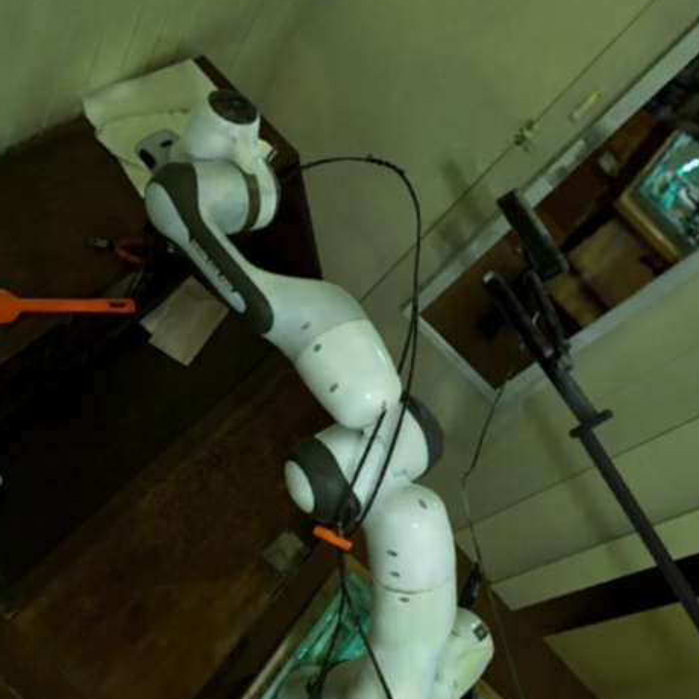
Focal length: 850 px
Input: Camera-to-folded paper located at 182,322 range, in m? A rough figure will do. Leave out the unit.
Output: 1.7
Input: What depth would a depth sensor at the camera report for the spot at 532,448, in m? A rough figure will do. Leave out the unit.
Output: 2.3
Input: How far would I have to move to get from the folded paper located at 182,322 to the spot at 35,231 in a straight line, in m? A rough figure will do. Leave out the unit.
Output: 0.4
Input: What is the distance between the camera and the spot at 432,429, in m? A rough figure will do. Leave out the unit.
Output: 1.1
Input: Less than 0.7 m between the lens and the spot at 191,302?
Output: No.
